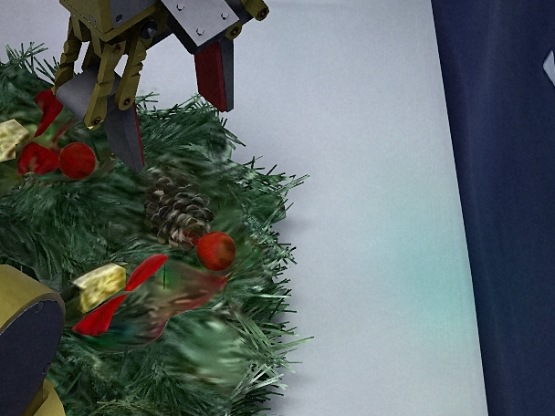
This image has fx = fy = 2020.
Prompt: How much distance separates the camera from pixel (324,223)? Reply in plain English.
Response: The photo places pixel (324,223) at a depth of 1.3 m.

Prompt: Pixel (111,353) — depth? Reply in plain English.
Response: By my estimate, pixel (111,353) is 1.1 m from the camera.

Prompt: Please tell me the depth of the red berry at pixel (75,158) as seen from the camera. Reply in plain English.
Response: Looking through the camera, the red berry at pixel (75,158) is about 1.2 m away.

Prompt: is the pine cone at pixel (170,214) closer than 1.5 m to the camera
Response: yes

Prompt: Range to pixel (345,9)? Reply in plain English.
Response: The camera sees pixel (345,9) at a depth of 1.4 m.

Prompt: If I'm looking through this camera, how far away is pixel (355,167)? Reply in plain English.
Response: Measured from the camera, pixel (355,167) is 1.3 m away.

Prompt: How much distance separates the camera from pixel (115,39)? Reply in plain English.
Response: The depth of pixel (115,39) is 1.0 m.

